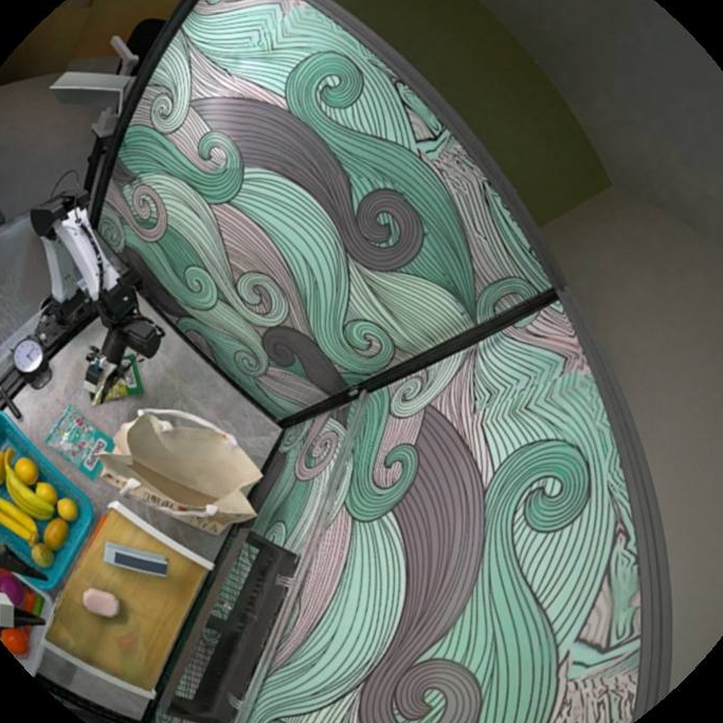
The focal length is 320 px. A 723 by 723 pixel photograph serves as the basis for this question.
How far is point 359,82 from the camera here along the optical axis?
0.407 m

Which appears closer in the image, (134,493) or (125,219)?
(134,493)

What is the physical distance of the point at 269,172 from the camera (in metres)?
0.564

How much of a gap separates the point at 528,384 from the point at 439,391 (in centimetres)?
21.1

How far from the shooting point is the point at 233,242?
0.704 metres

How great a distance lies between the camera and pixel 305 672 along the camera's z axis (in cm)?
32.5

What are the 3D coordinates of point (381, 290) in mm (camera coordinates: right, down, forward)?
(45, -157, 690)

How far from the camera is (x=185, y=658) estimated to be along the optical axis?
0.285m

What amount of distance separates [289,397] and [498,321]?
693 millimetres

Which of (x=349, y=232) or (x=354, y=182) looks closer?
(x=354, y=182)

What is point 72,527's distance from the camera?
44.7 centimetres

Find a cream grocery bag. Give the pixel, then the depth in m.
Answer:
(209, 499), 0.773 m

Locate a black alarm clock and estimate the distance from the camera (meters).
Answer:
[30,351], 0.484 meters

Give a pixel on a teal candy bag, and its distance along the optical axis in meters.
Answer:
[72, 432], 0.542 meters

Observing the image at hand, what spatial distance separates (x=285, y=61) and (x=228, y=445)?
80.8cm

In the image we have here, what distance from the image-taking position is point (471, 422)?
0.527 metres

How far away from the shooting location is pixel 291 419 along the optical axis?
1.048m

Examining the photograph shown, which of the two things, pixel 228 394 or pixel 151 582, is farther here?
pixel 228 394

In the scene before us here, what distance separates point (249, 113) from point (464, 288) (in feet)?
1.926

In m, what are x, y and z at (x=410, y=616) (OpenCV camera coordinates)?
(0.065, 0.341, 0.325)
